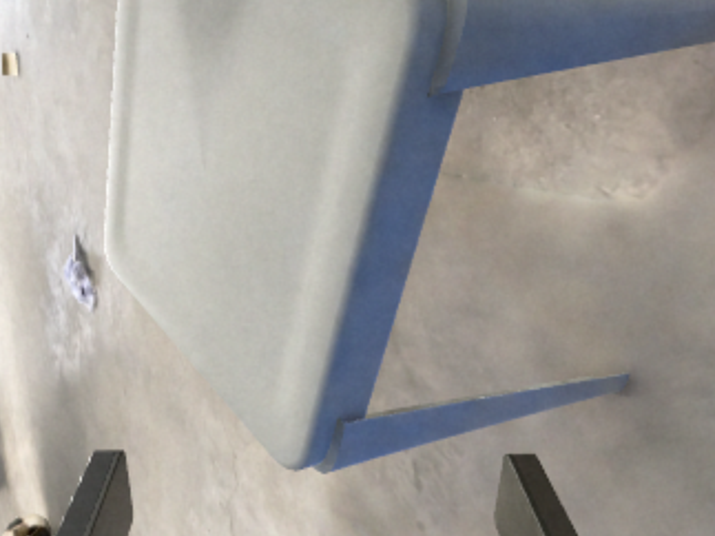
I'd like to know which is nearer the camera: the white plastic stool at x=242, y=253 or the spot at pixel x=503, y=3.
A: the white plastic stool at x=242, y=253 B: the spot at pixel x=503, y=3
B
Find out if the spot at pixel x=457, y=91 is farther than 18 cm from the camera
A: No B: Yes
B
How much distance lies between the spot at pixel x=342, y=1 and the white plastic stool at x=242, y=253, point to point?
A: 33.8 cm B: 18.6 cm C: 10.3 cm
B
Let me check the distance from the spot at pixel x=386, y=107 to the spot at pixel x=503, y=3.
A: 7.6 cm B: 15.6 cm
A
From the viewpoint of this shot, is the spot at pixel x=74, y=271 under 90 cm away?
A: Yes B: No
B
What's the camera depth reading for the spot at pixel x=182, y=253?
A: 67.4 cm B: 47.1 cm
B
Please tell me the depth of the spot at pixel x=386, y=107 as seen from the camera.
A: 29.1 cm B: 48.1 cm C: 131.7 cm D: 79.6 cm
A
